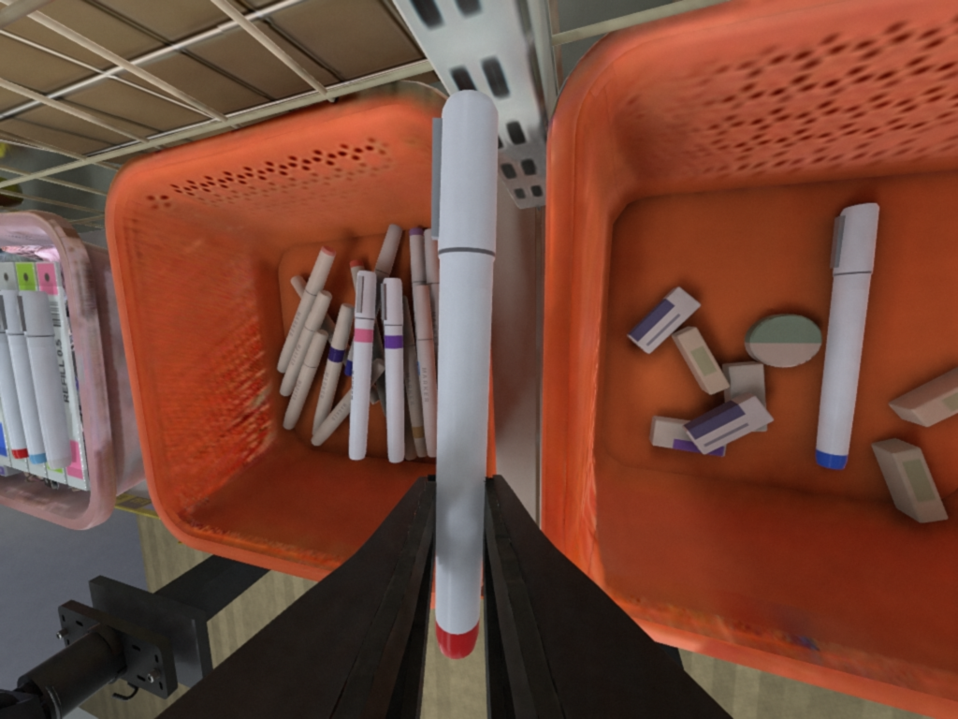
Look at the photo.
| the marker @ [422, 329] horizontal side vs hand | left |
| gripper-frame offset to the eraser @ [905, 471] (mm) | 228 right, 50 down, 60 forward |
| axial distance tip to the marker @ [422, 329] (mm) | 158 |
